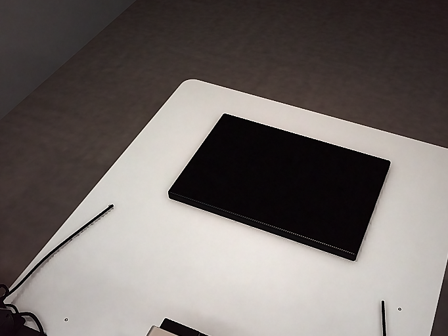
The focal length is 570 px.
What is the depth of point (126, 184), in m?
1.141
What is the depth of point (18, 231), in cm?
203.3
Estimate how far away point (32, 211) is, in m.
2.104
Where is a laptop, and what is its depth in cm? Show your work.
Location: (266, 166)
Opposite edges: (196, 151), (373, 211)
Size in pixels = sqrt((373 - 196)^2 + (211 - 151)^2) = 187 px
Actual size ≈ 37.8 cm
Depth = focal length * actual size / size in pixels = 570 * 37.8 / 187 = 115.2 cm
